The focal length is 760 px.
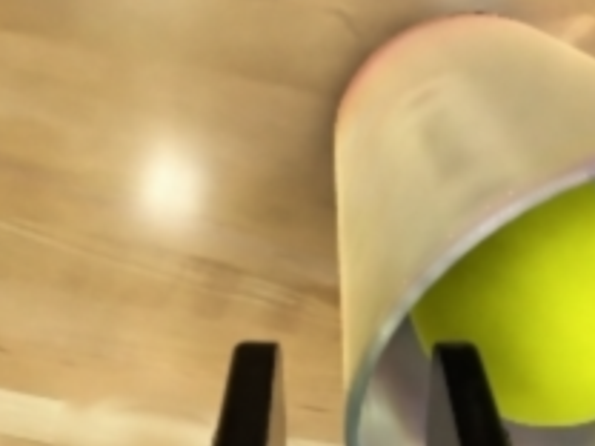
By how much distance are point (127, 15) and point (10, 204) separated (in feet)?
0.242

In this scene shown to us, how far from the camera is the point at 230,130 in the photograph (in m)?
0.222

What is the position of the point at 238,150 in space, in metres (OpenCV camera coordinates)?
(-0.018, -0.022, 0.226)

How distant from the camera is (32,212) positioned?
233 millimetres

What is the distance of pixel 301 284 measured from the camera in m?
0.254

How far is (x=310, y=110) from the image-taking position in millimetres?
221

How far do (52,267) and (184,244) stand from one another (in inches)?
1.81

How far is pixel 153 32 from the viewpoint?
0.205m

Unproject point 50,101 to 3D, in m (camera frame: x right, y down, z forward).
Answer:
(-0.073, -0.036, 0.214)

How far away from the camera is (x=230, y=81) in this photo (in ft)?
0.703

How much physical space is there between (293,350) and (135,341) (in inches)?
2.22

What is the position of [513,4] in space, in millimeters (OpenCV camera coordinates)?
(62, -64, 206)

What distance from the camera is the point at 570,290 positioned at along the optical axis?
126 millimetres

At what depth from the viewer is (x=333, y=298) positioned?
0.258m

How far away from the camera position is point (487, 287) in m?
0.133
